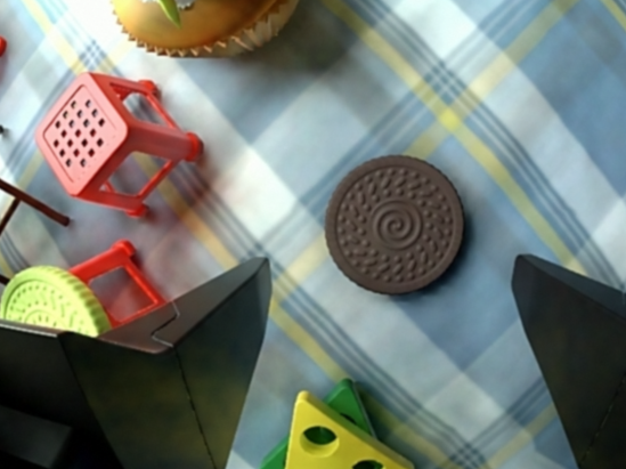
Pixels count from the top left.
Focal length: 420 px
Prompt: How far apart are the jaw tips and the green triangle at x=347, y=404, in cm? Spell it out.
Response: six centimetres

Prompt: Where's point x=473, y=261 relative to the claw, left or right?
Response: right

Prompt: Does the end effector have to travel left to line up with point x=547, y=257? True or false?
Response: false

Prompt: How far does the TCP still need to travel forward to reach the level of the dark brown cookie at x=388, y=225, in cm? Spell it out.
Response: three centimetres

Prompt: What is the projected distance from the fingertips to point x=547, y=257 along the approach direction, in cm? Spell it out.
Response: three centimetres

